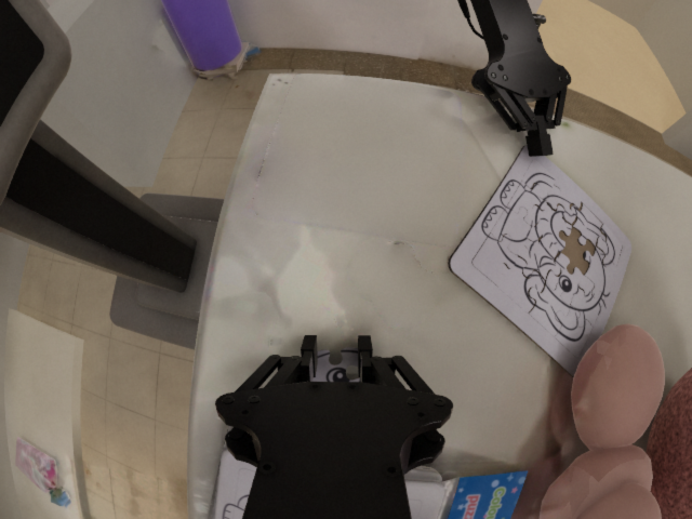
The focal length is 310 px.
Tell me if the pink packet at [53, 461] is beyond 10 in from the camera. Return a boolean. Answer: true
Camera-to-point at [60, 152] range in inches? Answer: 12.9 in
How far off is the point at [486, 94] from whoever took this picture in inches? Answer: 7.7 in
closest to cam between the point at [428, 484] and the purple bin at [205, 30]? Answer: the point at [428, 484]
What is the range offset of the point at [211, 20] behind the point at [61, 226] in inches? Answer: 26.9 in
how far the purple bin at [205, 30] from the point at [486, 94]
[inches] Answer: 58.6 in
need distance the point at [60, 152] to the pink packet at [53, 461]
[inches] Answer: 66.4 in
